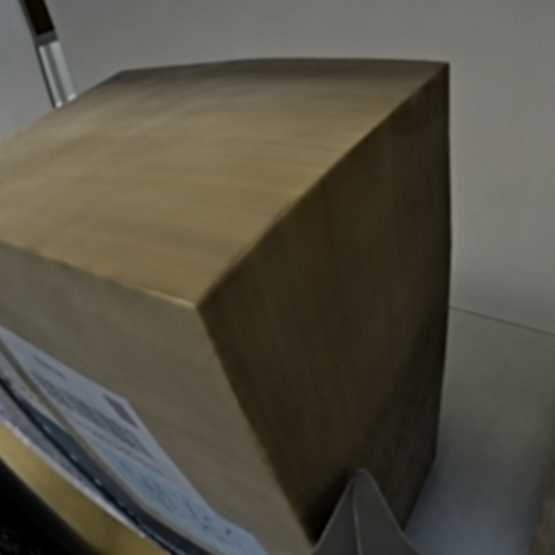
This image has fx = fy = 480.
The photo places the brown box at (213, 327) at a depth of 5.7cm.
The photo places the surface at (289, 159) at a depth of 7.7cm.
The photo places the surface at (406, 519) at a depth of 20.1cm.
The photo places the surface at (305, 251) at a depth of 7.2cm.
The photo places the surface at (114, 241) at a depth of 6.8cm.
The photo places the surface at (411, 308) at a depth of 12.4cm.
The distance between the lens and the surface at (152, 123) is 11.0cm.
